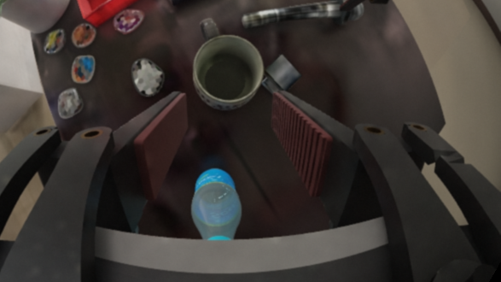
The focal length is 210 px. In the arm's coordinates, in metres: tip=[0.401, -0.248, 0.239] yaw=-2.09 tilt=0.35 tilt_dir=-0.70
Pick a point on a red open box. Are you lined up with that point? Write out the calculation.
Red open box: pixel (91, 7)
Spot straight below the gripper: (217, 119)
Offset right in the picture ≈ -0.276 m
Offset up in the picture ≈ 0.243 m
Picture right, in the arm's axes = (cos(yaw), sin(yaw)) = (cos(-2.09), sin(-2.09)) = (-0.496, -0.868)
Picture up, in the arm's axes = (-sin(yaw), cos(yaw)) = (0.868, -0.496)
Move = offset right × picture right + offset up × picture up = -0.276 × (-0.496, -0.868) + 0.243 × (0.868, -0.496) = (0.348, 0.119) m
Goal = tip + move = (0.401, -0.248) + (0.348, 0.119) = (0.749, -0.129) m
Distance to move = √(0.348² + 0.119²) = 0.368 m
Lined up (within 0.02 m)? 0.368 ≥ 0.02, so no
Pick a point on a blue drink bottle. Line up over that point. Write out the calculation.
Blue drink bottle: pixel (218, 187)
Spot straight below the gripper: (217, 119)
Offset right in the picture ≈ -0.003 m
Offset up in the picture ≈ -0.082 m
Picture right, in the arm's axes = (cos(yaw), sin(yaw)) = (cos(-2.09), sin(-2.09)) = (-0.496, -0.868)
Picture up, in the arm's axes = (-sin(yaw), cos(yaw)) = (0.868, -0.496)
Move = offset right × picture right + offset up × picture up = -0.003 × (-0.496, -0.868) + (-0.082) × (0.868, -0.496) = (-0.070, 0.043) m
Goal = tip + move = (0.401, -0.248) + (-0.070, 0.043) = (0.331, -0.205) m
Distance to move = √((-0.070)² + 0.043²) = 0.082 m
Lined up before the move (within 0.02 m)? 0.082 ≥ 0.02, so no
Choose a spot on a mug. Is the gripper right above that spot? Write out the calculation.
Mug: pixel (238, 71)
Spot straight below the gripper: (217, 119)
Offset right in the picture ≈ 0.036 m
Offset up in the picture ≈ 0.083 m
Picture right, in the arm's axes = (cos(yaw), sin(yaw)) = (cos(-2.09), sin(-2.09)) = (-0.496, -0.868)
Picture up, in the arm's axes = (-sin(yaw), cos(yaw)) = (0.868, -0.496)
Move = offset right × picture right + offset up × picture up = 0.036 × (-0.496, -0.868) + 0.083 × (0.868, -0.496) = (0.054, -0.072) m
Goal = tip + move = (0.401, -0.248) + (0.054, -0.072) = (0.455, -0.320) m
Distance to move = √(0.054² + (-0.072)²) = 0.090 m
Lined up (within 0.02 m)? 0.090 ≥ 0.02, so no
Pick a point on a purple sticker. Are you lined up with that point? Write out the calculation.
Purple sticker: pixel (129, 25)
Spot straight below the gripper: (217, 119)
Offset right in the picture ≈ -0.175 m
Offset up in the picture ≈ 0.185 m
Picture right, in the arm's axes = (cos(yaw), sin(yaw)) = (cos(-2.09), sin(-2.09)) = (-0.496, -0.868)
Picture up, in the arm's axes = (-sin(yaw), cos(yaw)) = (0.868, -0.496)
Move = offset right × picture right + offset up × picture up = -0.175 × (-0.496, -0.868) + 0.185 × (0.868, -0.496) = (0.247, 0.060) m
Goal = tip + move = (0.401, -0.248) + (0.247, 0.060) = (0.648, -0.188) m
Distance to move = √(0.247² + 0.060²) = 0.254 m
Lined up (within 0.02 m)? 0.254 ≥ 0.02, so no
